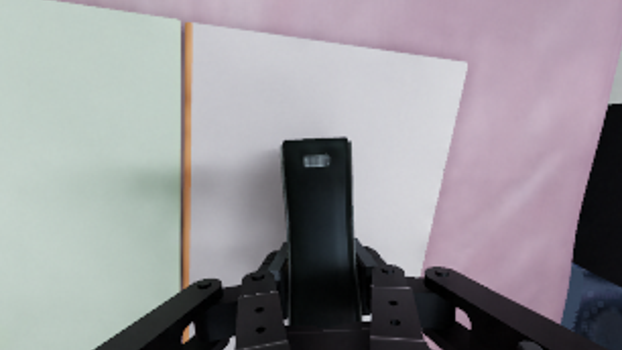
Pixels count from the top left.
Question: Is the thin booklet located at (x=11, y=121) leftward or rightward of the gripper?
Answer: Should be left.

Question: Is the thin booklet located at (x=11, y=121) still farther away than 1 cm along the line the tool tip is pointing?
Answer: yes

